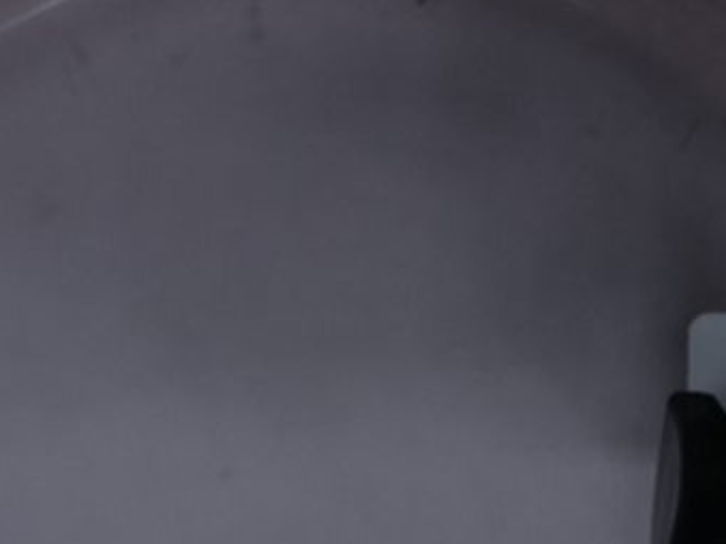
Question: Estimate the distance that separates point (598, 487) and point (669, 491). [inches]
Answer: Around 1.6 inches.

Question: Depth of point (643, 305) from the viewer? [inches]
Answer: About 5.8 inches.

Question: By how much does the camera's distance to point (555, 97) exceed its distance to point (669, 491)? [inches]
Answer: Point (555, 97) is farther by 1.6 inches.

Question: How far are point (570, 165) and point (643, 305) from each other? [inches]
Answer: About 0.9 inches, straight-line.

Question: Please verify whether the lens is less than 4 inches from point (598, 487).
Answer: no

Question: How far into the scene is point (386, 159), counting from the camera? [inches]
Answer: Close to 5.9 inches.

